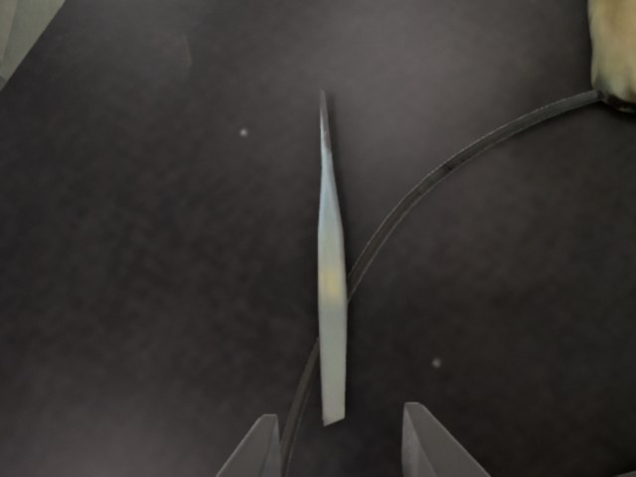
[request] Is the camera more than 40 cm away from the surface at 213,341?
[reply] Nope.
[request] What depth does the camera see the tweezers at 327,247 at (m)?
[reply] Estimated at 0.179 m.
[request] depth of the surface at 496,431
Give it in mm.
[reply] I'd estimate 174 mm.
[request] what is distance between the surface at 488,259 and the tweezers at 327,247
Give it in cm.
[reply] Close to 5.0 cm.
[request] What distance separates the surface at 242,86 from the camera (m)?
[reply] It's about 0.196 m away.
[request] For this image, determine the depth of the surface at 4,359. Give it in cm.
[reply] It's roughly 18.0 cm from the lens.
